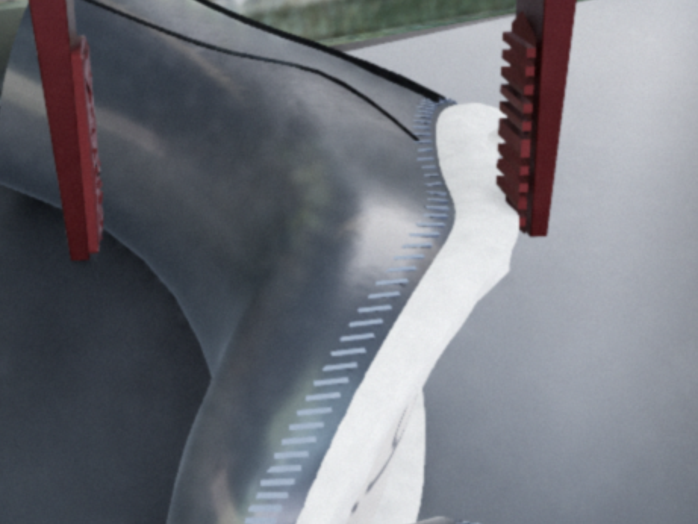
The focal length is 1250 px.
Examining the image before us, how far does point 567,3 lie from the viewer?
0.872 feet

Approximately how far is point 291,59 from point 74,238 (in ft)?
0.393

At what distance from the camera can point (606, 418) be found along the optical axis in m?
0.355

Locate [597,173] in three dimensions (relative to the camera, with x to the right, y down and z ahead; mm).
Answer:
(95, -34, 478)

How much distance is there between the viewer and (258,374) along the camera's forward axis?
21.9 cm

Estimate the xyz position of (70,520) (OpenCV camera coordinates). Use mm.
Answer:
(-64, 60, 287)

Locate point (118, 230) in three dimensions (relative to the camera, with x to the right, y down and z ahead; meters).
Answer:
(-0.063, -0.008, 0.344)

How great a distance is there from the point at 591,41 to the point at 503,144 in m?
0.311

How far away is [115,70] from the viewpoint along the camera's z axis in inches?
13.46

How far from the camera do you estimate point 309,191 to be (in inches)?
10.89

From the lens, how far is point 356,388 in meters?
0.219

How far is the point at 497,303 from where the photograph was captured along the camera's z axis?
1.289ft

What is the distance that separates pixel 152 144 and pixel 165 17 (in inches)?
2.30

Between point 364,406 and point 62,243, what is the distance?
0.185 metres

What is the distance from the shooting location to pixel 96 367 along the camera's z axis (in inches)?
13.09

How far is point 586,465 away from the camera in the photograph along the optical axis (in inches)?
13.25
